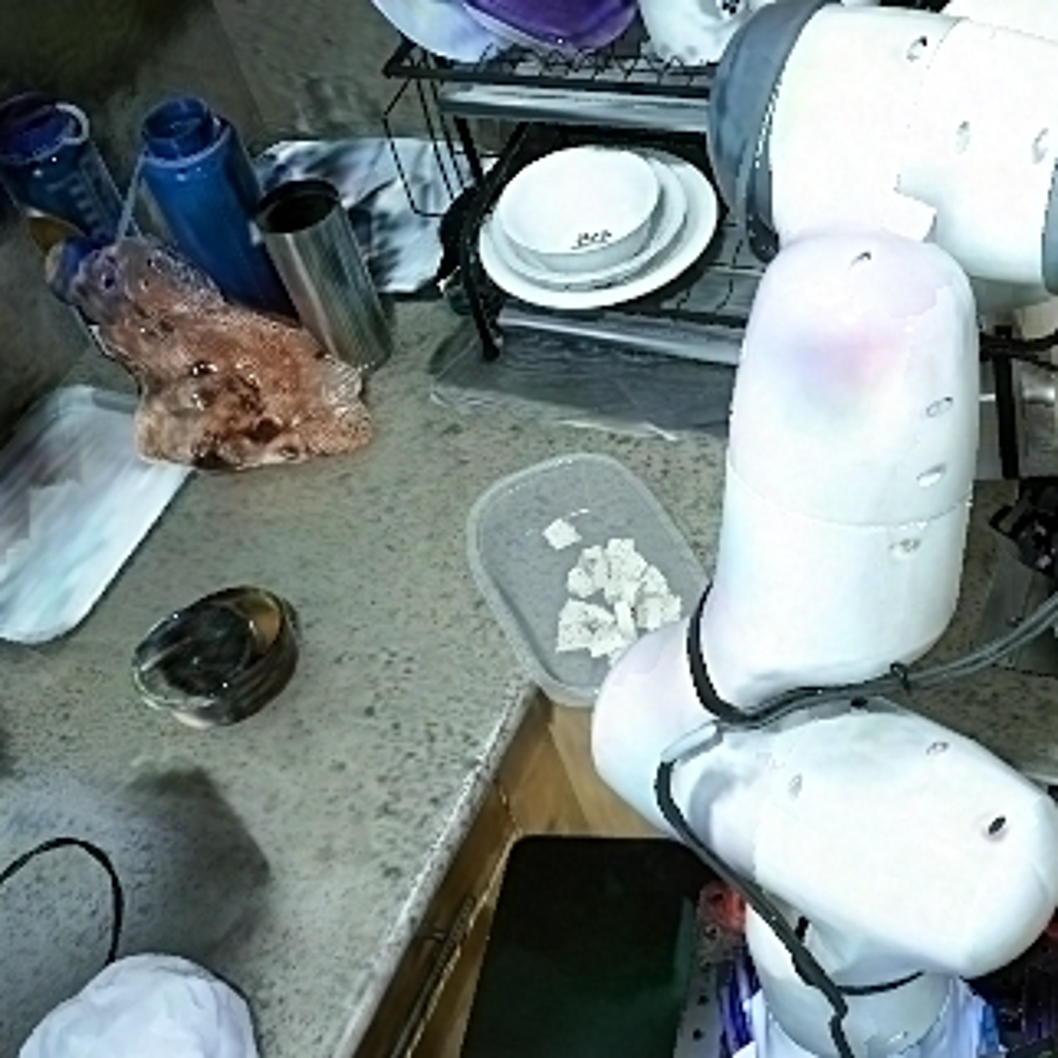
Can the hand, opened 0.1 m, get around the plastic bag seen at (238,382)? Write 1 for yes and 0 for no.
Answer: 0
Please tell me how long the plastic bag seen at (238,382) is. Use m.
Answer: 0.25 m
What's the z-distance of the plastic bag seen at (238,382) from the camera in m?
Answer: 1.67 m
